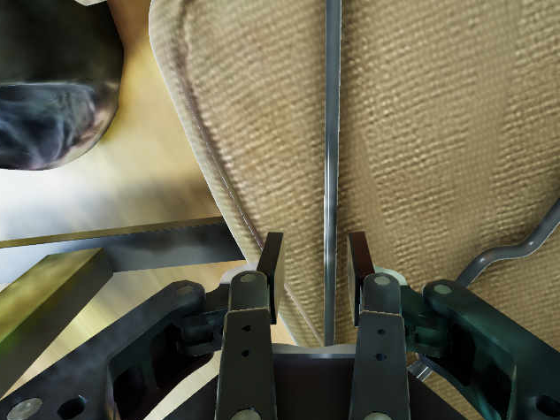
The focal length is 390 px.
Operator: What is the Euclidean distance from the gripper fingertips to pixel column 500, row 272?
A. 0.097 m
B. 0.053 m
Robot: A. 0.097 m
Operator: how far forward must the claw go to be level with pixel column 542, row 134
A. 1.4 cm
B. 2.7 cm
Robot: A. 1.4 cm
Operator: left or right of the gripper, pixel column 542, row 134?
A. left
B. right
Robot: B. right
